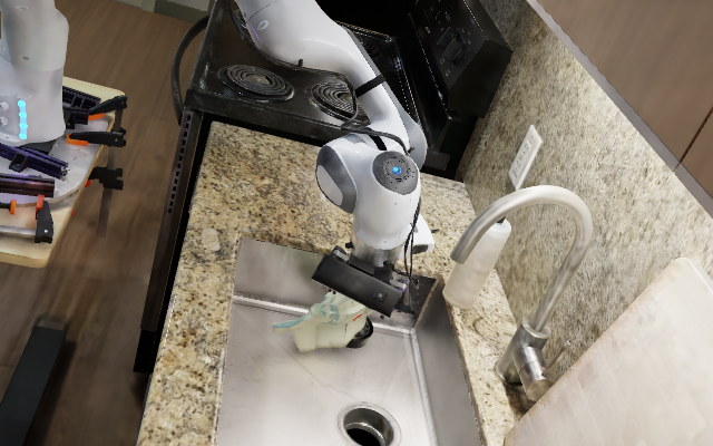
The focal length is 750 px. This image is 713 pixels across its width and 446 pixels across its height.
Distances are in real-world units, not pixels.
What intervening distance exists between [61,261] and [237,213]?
1285mm

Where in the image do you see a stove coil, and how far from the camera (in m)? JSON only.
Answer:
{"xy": [262, 86], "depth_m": 1.741}

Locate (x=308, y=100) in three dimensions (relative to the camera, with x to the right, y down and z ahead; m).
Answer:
(-0.115, -0.290, 1.784)

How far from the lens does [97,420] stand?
6.435 feet

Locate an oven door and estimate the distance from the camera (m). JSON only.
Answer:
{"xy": [156, 299], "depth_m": 1.931}

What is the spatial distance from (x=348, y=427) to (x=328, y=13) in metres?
1.56

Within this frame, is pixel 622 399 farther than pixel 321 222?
No

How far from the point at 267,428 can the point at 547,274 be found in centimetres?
53.4

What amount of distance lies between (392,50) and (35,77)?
119.2cm

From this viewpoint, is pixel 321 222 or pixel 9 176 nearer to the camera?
pixel 9 176

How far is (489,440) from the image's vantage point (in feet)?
3.58

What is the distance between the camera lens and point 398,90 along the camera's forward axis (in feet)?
6.63

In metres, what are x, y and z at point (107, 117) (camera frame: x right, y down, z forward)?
(-0.546, -0.231, 1.642)

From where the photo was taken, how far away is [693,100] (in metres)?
0.50

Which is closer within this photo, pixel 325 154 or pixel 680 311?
pixel 680 311

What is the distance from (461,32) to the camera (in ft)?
5.73

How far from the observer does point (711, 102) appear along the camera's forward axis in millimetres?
484

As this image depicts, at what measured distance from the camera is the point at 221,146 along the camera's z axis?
5.153 ft

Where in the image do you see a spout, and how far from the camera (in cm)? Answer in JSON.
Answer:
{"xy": [583, 225], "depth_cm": 106.1}

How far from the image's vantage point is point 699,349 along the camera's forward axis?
837 millimetres
